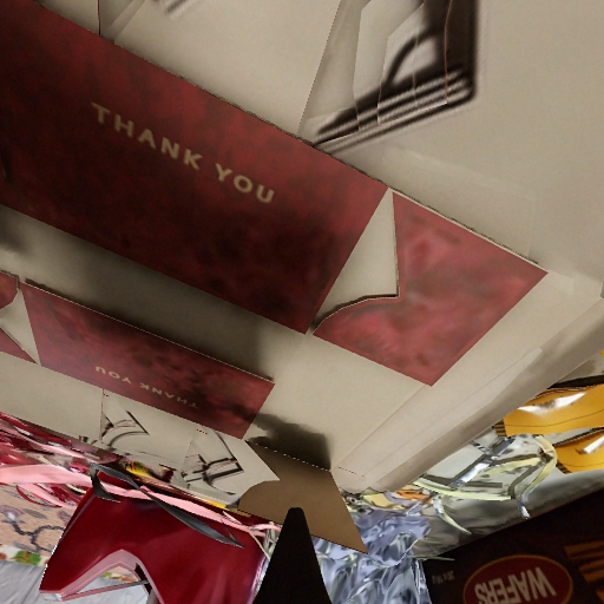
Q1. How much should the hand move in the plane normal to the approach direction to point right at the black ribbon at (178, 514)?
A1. left by 0.089 m, then down by 0.096 m

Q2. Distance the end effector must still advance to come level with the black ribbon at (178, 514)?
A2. 0.085 m

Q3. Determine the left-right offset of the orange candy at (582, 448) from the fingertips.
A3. right by 0.170 m

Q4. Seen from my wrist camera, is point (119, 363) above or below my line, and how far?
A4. up by 0.029 m

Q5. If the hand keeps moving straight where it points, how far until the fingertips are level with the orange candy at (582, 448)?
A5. 0.062 m

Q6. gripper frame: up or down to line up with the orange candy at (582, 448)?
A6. down

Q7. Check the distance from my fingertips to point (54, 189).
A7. 0.153 m

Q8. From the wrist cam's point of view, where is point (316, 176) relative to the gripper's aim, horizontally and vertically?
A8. right by 0.007 m, then up by 0.119 m

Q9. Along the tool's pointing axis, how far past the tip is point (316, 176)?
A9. 0.020 m

